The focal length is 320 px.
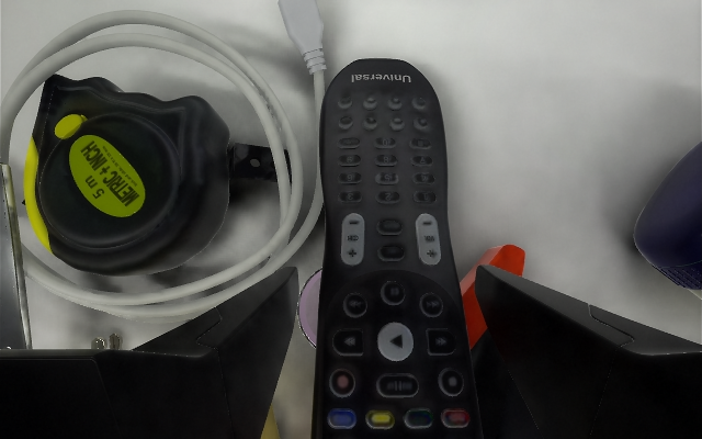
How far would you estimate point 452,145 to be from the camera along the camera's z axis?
0.482 feet

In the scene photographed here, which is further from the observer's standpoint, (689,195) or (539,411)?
(689,195)

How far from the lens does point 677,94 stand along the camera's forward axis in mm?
147

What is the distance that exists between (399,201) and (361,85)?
0.053 metres

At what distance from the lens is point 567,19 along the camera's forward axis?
0.154 meters

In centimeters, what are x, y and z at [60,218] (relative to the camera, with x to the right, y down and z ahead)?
(-10.2, 0.0, 11.2)

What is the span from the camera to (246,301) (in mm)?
76

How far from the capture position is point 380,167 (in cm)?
11.5

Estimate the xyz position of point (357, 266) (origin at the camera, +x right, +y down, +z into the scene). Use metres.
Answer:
(0.002, 0.015, 0.102)

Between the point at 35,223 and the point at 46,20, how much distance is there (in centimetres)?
12.1

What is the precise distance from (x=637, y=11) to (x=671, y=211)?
0.341 feet

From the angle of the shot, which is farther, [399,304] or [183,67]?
[183,67]

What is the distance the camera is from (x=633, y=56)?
0.492 ft

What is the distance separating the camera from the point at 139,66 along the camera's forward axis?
0.518 ft

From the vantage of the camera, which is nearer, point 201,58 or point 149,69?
point 201,58

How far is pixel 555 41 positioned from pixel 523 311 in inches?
5.55

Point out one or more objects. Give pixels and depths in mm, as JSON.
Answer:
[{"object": "black handset", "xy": [405, 357], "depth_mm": 92}, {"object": "white cable coil", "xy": [297, 18], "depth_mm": 137}]

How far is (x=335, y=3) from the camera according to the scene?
0.522ft
